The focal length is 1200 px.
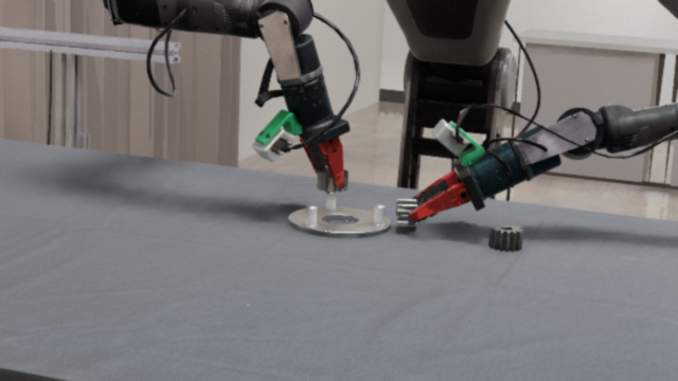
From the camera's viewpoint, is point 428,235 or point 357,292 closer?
point 357,292

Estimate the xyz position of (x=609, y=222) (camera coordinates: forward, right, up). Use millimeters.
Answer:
(1693, 382, -46)

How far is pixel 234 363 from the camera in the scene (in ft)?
3.602

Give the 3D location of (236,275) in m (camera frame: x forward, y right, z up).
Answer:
(1.362, -0.116, -0.097)

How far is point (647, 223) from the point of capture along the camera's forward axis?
66.86 inches

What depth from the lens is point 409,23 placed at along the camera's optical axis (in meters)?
1.979

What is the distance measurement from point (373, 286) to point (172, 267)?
0.234 m

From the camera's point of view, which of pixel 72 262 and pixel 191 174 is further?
pixel 191 174

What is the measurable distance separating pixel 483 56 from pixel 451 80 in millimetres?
107

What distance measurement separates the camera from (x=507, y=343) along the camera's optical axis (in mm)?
1186

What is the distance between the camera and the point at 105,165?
1.901 meters

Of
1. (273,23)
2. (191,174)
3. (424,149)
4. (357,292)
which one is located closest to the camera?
(357,292)

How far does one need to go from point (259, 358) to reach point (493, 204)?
732 mm

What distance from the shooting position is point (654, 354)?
1177mm

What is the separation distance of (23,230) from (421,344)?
0.590 metres

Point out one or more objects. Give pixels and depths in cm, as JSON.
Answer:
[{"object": "silver carrier plate", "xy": [316, 225], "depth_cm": 156.4}, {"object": "gear", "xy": [329, 185], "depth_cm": 162.9}]

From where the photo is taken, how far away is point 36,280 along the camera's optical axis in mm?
1307

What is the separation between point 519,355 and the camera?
1.156m
